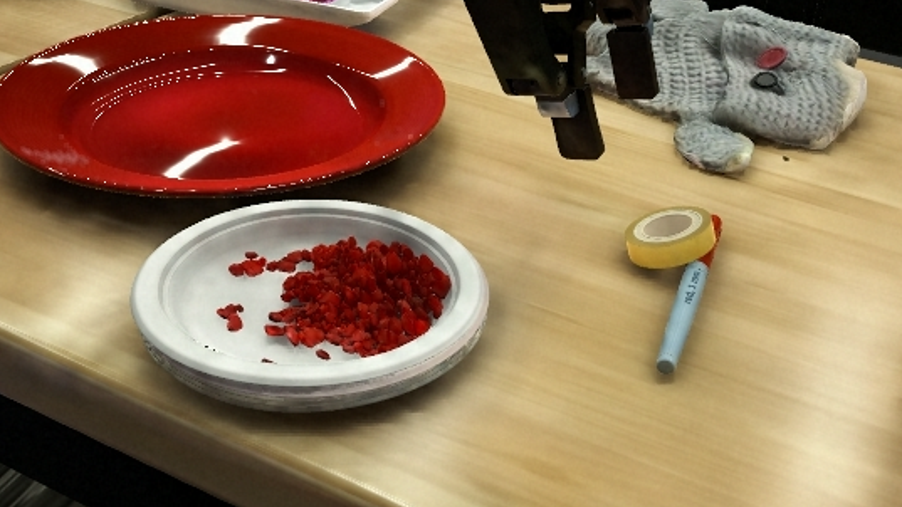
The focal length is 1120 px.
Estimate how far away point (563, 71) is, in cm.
48.5
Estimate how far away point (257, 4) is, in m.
0.811
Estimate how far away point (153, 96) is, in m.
0.704
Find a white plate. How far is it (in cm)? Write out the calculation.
Pixel: (182, 306)
Opposite edges: (131, 292), (482, 292)
Apparent size = 482 − 131 = 351 px
Real size ≈ 15.2 cm
Distance from the camera = focal length × real size / apparent size = 1120 × 15.2 / 351 = 48.5 cm
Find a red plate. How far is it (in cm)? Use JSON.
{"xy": [175, 93], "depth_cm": 71.0}
